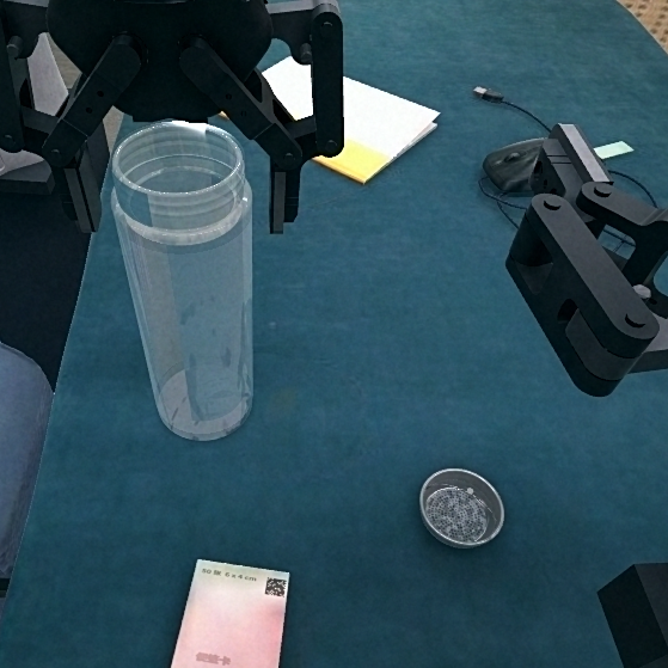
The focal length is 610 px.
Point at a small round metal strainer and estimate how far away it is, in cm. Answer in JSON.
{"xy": [451, 503], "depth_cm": 38.7}
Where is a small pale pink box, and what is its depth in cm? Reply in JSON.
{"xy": [241, 642], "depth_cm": 30.8}
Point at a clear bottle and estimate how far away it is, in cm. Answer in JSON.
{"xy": [187, 234], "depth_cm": 27.1}
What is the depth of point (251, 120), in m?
0.248
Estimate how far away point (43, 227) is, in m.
0.616
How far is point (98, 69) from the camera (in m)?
0.228
